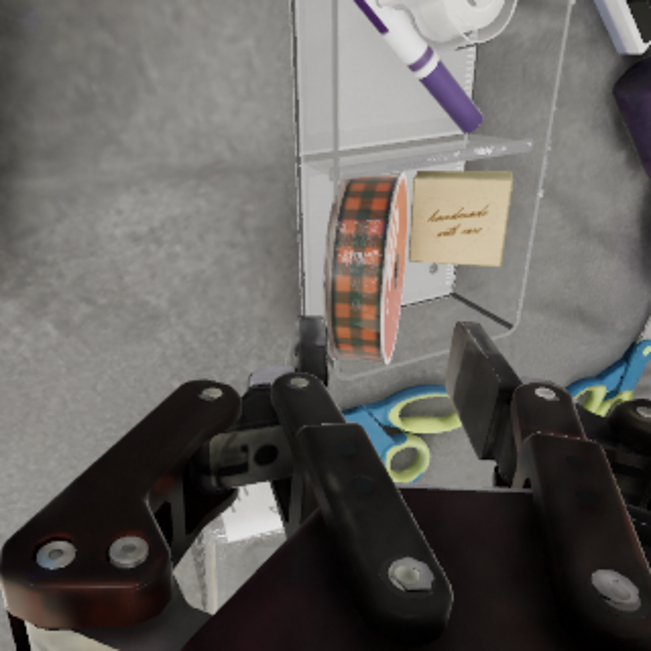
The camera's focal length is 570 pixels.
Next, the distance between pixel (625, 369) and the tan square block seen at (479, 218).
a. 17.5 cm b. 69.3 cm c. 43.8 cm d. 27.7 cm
d. 27.7 cm

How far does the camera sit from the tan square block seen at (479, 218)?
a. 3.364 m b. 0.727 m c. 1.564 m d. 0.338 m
d. 0.338 m

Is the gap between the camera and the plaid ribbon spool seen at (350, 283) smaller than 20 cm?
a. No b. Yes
a. No

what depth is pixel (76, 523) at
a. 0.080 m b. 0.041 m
a. 0.080 m

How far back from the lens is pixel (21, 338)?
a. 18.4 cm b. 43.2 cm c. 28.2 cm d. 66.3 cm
c. 28.2 cm

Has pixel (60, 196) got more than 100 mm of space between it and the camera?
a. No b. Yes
b. Yes

